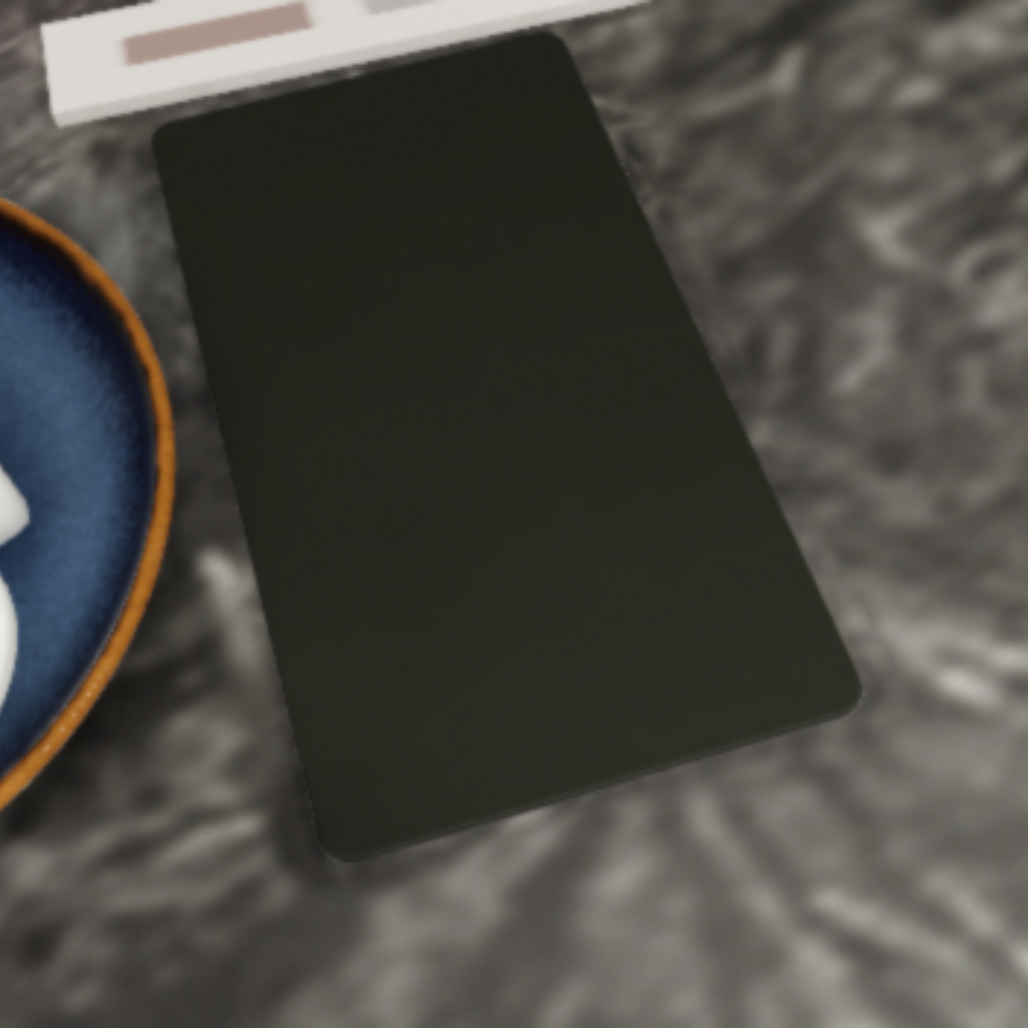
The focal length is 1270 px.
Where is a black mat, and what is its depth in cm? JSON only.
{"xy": [470, 461], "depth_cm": 33.7}
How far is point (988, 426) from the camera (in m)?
0.341
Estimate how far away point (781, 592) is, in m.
0.317
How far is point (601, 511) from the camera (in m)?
0.329
